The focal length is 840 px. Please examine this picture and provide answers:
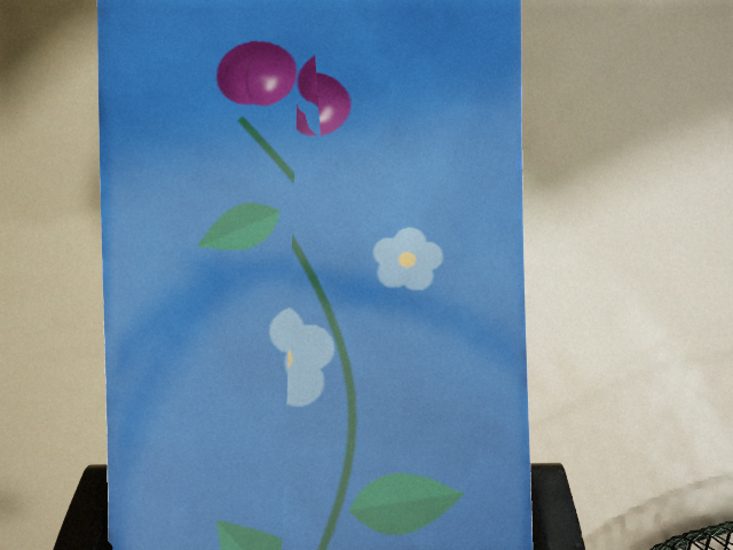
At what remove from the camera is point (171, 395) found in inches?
3.90

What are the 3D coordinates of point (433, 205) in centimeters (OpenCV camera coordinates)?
(0.8, -0.8, 10.1)

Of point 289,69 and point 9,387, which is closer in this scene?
point 289,69

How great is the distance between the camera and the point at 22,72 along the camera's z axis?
0.295 m

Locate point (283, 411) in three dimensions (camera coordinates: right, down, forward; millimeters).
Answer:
(-10, 16, 97)

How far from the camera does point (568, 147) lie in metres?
0.300

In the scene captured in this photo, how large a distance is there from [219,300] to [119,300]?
12 mm

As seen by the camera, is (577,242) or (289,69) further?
(577,242)

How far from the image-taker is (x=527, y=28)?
0.276 metres

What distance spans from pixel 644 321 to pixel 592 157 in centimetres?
8.0

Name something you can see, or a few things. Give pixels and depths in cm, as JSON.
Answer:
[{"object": "black wire basket", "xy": [691, 540], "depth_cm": 40.2}]

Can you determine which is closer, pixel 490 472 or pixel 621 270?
pixel 490 472

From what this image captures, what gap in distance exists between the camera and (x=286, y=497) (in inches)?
3.74

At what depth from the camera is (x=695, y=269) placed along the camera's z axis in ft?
1.071

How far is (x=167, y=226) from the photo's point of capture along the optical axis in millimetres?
103

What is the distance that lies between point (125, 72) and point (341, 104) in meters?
0.028

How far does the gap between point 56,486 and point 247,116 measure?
368 millimetres

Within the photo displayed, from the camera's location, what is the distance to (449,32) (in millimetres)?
105
